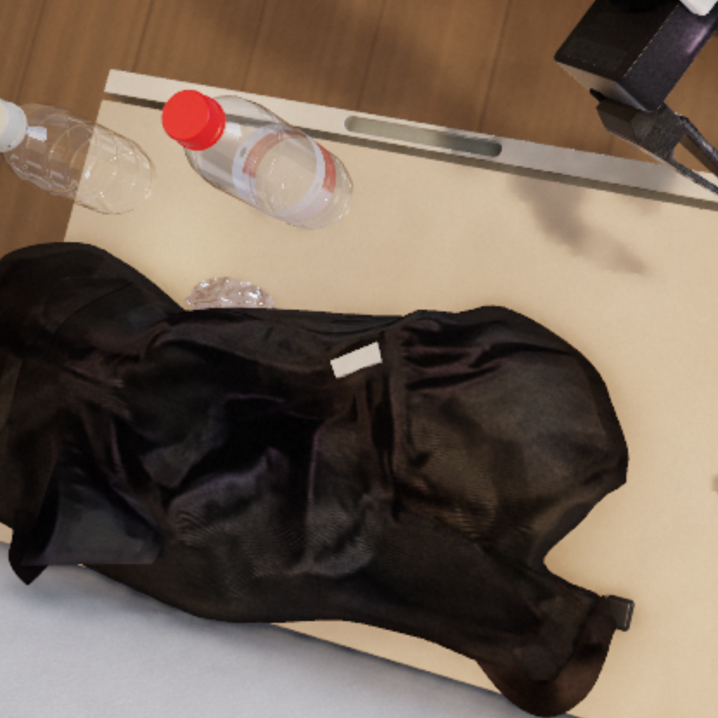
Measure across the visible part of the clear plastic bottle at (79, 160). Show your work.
Real span ~ 5.8 cm
Edge pixels: (61, 198), (98, 123)
Span in the image = sqrt((98 - 61)**2 + (198 - 123)**2) = 84 px
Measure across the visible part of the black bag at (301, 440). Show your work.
Real span ~ 20.5 cm
Edge pixels: (255, 622), (335, 313)
Span in the image = sqrt((335 - 255)**2 + (622 - 313)**2) = 319 px
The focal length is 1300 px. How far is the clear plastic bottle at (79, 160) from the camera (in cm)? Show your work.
Depth = focal length * real span / span in the image = 1300 * 5.8 / 84 = 89.8 cm
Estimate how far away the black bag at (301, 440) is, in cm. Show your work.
Depth = focal length * real span / span in the image = 1300 * 20.5 / 319 = 83.5 cm
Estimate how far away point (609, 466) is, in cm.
78.7
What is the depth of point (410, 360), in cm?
80.7
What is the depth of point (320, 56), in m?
1.68
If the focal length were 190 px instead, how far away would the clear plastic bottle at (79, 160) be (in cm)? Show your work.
Depth = focal length * real span / span in the image = 190 * 5.8 / 84 = 13.1 cm
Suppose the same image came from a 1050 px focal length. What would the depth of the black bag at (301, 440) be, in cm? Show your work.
Depth = focal length * real span / span in the image = 1050 * 20.5 / 319 = 67.5 cm
